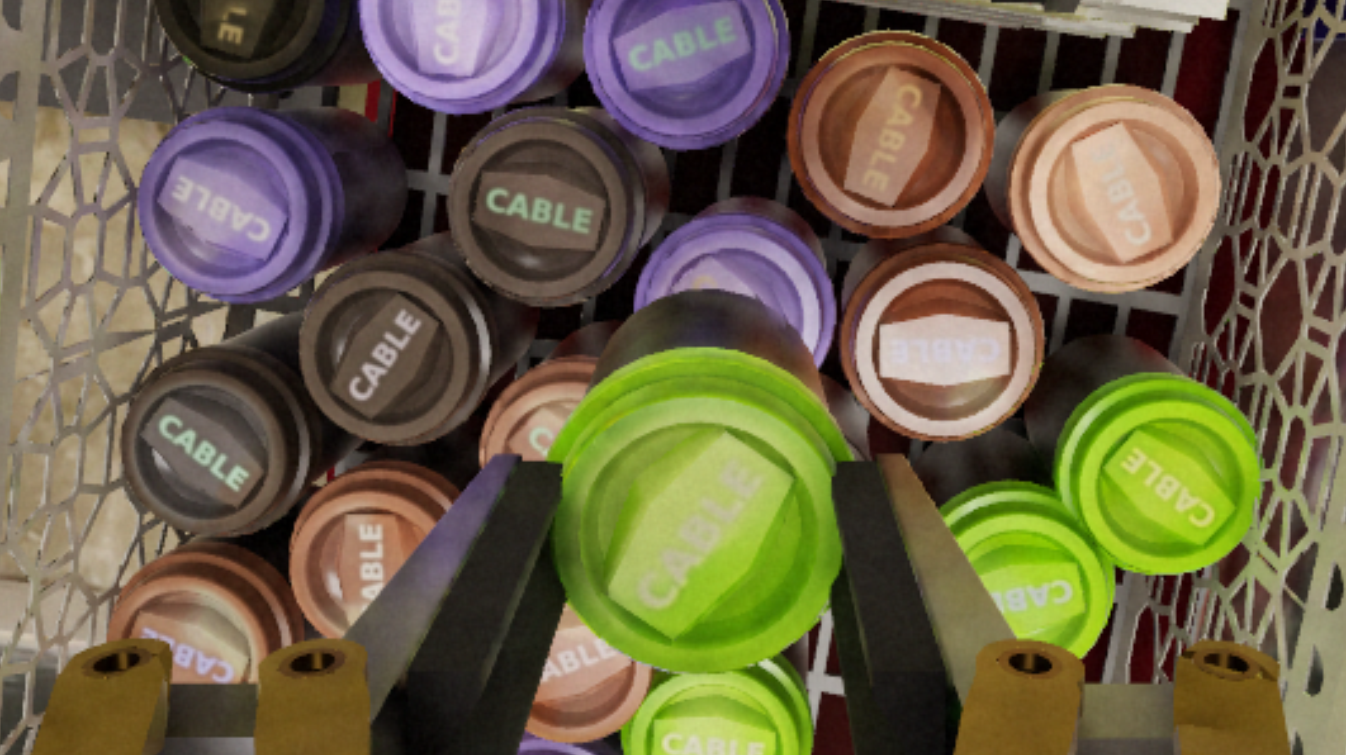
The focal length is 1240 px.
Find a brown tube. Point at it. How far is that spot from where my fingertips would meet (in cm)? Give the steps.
Where the fingertips would meet: at (699, 519), depth ≈ 19.5 cm
Brown tube: at (865, 115), depth ≈ 29.9 cm
Forward = object depth − fingertip depth = 29.9 − 19.5 = 10.4 cm
Right of the fingertips ≈ 3.7 cm
Down from the fingertips ≈ -7.3 cm
Distance = √(forward² + right² + down²) = √(10.4² + 3.7² + (-7.3)²) = 13.2 cm
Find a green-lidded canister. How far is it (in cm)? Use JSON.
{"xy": [733, 576], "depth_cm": 18.7}
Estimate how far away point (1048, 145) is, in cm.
29.7
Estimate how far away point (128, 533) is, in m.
1.191
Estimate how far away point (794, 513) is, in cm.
19.0
